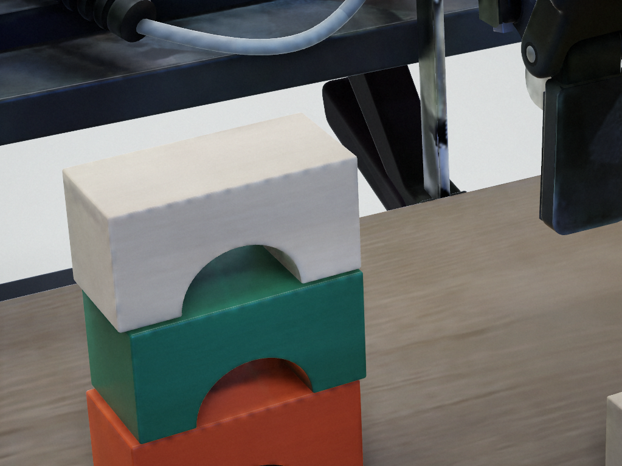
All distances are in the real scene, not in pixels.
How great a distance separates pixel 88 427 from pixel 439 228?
0.142 meters

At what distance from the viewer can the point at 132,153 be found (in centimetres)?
50.4

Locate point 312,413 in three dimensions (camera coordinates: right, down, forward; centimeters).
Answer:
(0.0, 4.3, 52.1)

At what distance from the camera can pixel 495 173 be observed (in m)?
2.252

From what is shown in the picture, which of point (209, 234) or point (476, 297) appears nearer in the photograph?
point (209, 234)

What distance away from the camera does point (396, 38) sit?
2.445 feet

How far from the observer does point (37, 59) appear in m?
0.726

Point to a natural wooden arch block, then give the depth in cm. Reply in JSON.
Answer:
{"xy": [280, 183], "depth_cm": 49.1}

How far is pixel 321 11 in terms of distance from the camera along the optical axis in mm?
755

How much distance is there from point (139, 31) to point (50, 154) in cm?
164.4

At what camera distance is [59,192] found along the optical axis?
2.259 m

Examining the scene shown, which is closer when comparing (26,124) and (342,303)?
(342,303)

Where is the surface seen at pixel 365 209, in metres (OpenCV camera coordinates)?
(0.055, -0.023, 2.193)

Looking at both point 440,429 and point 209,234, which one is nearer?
point 209,234

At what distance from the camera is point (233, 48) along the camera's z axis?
703 millimetres

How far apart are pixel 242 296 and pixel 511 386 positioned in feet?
0.338

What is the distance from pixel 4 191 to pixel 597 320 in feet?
5.616

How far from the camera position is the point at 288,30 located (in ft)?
2.431
